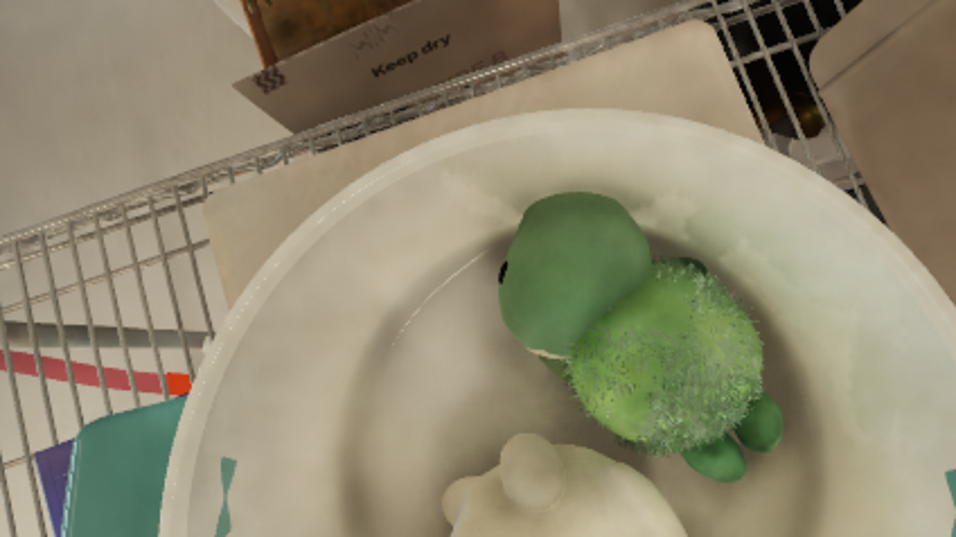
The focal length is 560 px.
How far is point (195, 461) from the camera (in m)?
0.09
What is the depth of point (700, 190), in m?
0.10
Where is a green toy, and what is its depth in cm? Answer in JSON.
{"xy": [686, 337], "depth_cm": 11.0}
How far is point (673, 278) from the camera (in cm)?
12.0
